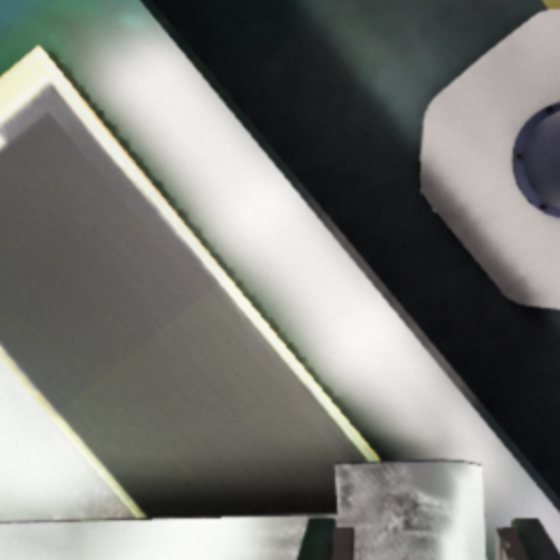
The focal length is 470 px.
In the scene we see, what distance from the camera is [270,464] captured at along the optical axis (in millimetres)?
152

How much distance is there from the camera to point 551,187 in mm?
670

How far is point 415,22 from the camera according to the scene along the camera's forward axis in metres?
0.784

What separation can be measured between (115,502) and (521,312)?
84.8 centimetres

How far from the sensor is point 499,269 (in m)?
0.804

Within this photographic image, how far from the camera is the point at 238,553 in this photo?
0.141m

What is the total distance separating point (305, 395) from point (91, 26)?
0.126m

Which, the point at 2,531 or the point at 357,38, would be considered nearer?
the point at 2,531

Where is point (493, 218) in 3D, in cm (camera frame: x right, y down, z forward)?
(38.5, -11.2, 78.9)

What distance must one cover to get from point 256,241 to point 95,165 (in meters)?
0.051

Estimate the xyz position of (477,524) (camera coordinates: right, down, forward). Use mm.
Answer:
(49, 58, 120)

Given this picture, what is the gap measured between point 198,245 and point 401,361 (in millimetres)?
69

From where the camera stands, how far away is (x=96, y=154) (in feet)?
0.476

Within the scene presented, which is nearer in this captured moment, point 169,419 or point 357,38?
point 169,419

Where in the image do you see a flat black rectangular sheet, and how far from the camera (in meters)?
(147,414), 0.156 meters

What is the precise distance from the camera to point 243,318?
14.6 cm

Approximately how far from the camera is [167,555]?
14.5 cm
